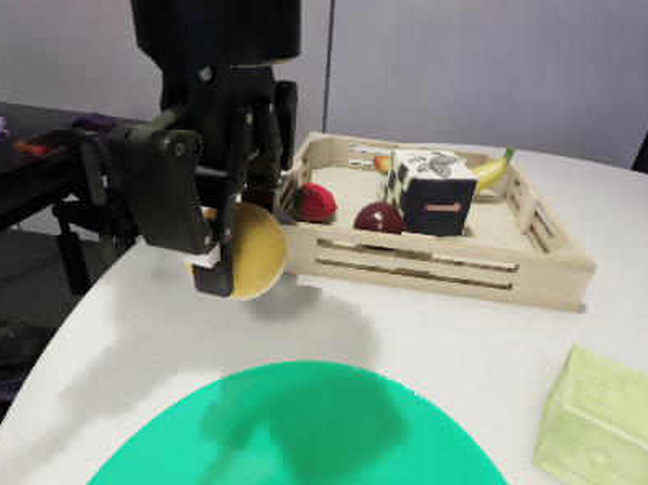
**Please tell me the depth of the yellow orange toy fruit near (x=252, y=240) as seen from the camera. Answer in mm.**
226 mm

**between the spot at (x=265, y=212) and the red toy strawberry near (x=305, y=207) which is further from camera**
The red toy strawberry near (x=305, y=207)

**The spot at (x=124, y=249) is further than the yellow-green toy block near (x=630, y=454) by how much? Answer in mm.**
347 mm

